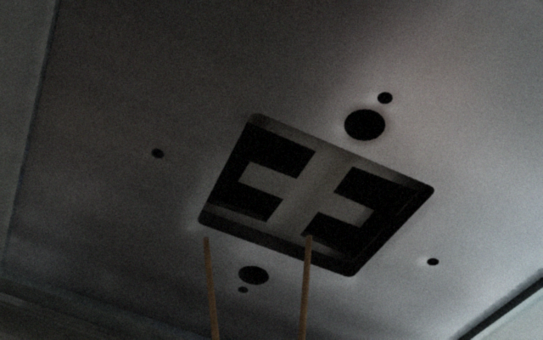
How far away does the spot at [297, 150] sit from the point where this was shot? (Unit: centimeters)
16.0 cm.
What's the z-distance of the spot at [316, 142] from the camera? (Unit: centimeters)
14.7 cm.
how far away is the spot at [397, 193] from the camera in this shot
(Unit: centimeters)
16.7 cm.
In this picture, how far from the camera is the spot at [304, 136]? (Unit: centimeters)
14.6 cm.
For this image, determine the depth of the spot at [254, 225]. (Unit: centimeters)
17.1 cm.
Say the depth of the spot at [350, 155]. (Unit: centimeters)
14.9 cm.
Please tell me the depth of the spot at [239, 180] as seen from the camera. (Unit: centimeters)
15.9 cm.
